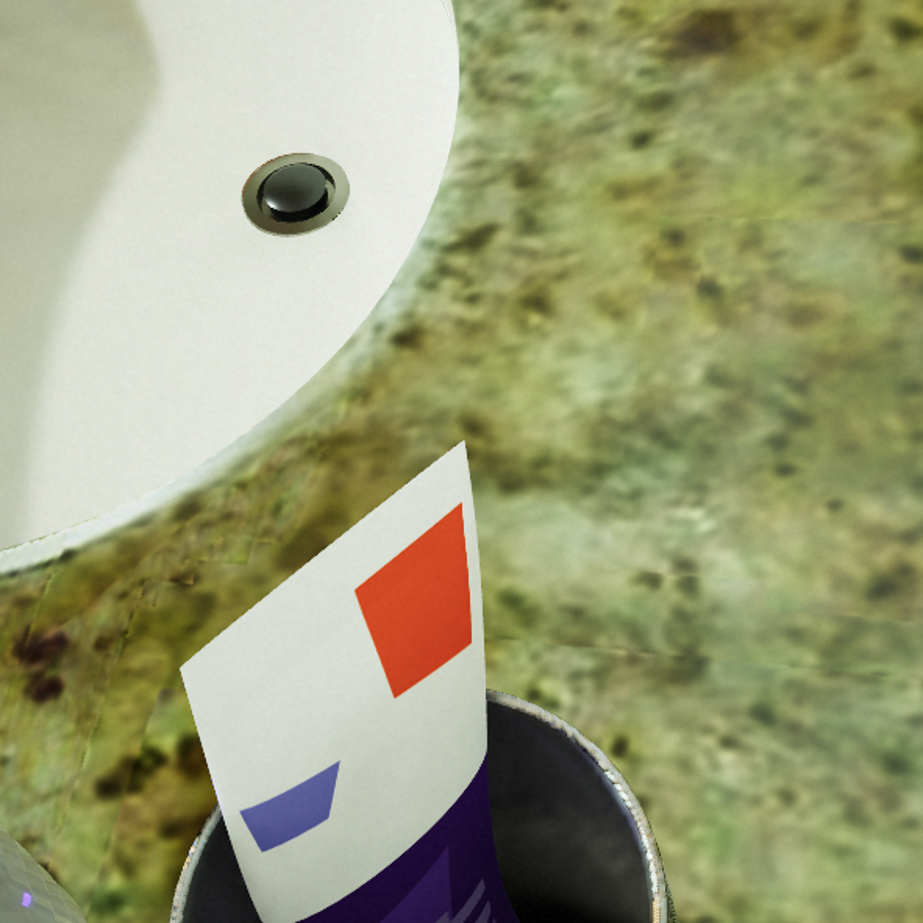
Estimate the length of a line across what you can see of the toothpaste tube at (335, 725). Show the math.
Physical size ≈ 4.6 cm
Edges: (202, 746), (485, 703)
Size in pixels = √((485 - 202)² + (746 - 703)²) = 286 px
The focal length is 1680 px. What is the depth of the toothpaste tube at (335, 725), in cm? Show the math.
Depth = focal length × physical size / size in pixels = 1680 × 4.6 / 286 = 27.0 cm
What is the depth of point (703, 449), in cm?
44.0
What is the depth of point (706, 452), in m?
0.439
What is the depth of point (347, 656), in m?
0.269
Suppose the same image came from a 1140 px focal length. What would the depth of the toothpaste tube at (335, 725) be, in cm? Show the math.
Depth = focal length × physical size / size in pixels = 1140 × 4.6 / 286 = 18.3 cm
